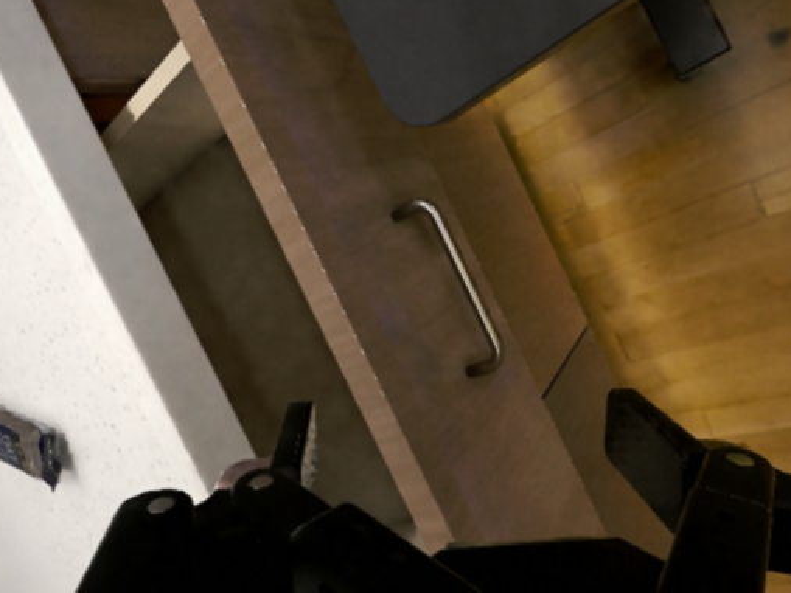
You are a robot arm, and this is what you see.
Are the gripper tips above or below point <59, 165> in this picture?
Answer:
Below
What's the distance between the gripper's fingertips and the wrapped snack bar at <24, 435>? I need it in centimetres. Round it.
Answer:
33 cm
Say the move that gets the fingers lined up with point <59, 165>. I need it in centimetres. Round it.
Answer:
19 cm to the left, 7 cm up
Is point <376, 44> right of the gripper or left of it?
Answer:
Left
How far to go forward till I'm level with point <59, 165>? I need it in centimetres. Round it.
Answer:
14 cm
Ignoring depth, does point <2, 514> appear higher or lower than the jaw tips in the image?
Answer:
Lower
